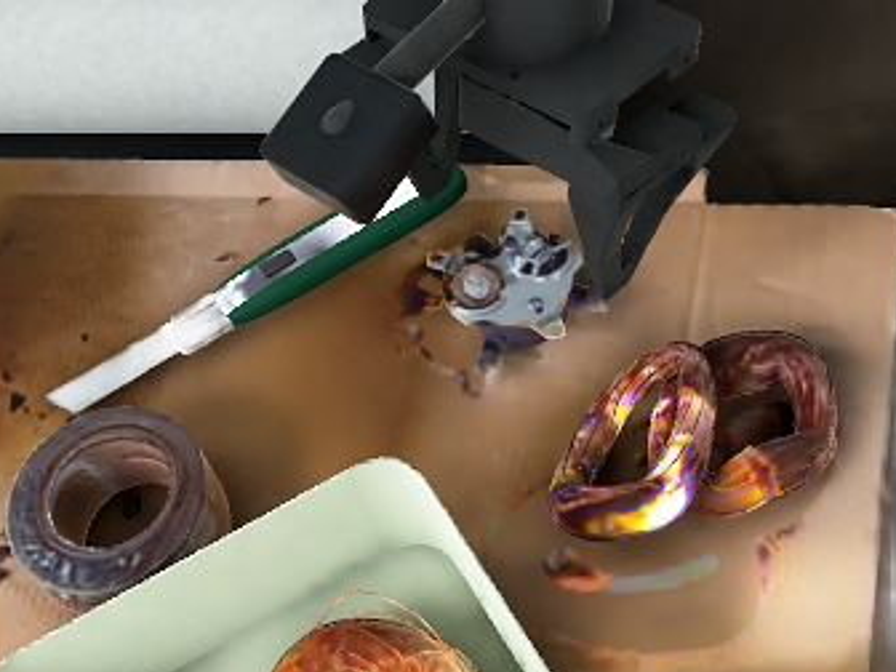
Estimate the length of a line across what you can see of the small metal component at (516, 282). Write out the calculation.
Physical span ≈ 5.9 cm
Endpoints: (456, 318), (577, 248)
Span in the image = √((577 − 456)² + (318 − 248)²) = 140 px
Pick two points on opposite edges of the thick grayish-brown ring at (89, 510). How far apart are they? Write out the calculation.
Physical span ≈ 8.4 cm
Endpoints: (13, 552), (199, 450)
Span in the image = √((199 − 13)² + (552 − 450)²) = 212 px
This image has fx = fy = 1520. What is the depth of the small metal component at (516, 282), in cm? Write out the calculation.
Distance from the camera = focal length × physical span ÷ span in the image = 1520 × 5.9 ÷ 140 = 64.1 cm
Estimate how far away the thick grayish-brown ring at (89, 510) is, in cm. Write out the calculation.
Distance from the camera = focal length × physical span ÷ span in the image = 1520 × 8.4 ÷ 212 = 60.2 cm
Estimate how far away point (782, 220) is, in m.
0.621
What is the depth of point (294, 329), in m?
0.666
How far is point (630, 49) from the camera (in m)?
0.506
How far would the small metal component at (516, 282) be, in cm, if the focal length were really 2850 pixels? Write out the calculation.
Distance from the camera = focal length × physical span ÷ span in the image = 2850 × 5.9 ÷ 140 = 120.1 cm
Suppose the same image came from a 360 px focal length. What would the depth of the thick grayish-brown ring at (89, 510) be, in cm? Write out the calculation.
Distance from the camera = focal length × physical span ÷ span in the image = 360 × 8.4 ÷ 212 = 14.3 cm
